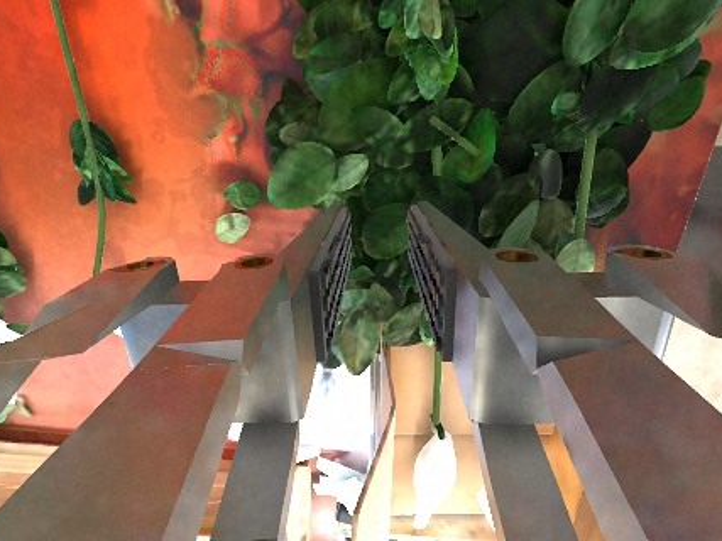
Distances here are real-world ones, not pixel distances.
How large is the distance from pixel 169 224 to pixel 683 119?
0.403m

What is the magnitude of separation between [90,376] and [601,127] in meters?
0.540

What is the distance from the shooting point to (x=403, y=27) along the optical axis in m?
0.200

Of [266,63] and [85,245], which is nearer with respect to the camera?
[266,63]

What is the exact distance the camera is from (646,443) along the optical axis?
0.067ft

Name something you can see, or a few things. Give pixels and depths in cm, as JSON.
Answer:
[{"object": "leafy plant stem", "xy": [95, 151], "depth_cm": 29.6}]

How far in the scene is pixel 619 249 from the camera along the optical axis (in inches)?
2.17

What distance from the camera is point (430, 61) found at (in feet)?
0.653

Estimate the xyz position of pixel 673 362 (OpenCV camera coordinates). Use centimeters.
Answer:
(112.5, 33.2, 129.7)

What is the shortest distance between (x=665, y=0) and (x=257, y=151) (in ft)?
0.908

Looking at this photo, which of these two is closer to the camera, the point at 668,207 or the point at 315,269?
the point at 315,269

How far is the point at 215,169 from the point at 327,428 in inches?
11.57

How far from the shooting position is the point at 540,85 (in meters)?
0.205

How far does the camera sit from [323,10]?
222 mm

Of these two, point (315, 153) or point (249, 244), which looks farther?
point (249, 244)

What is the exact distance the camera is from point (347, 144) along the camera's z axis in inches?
8.25

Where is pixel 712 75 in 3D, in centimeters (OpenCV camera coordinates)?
(27.6, -15.4, 28.3)

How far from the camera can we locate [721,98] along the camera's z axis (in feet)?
0.947
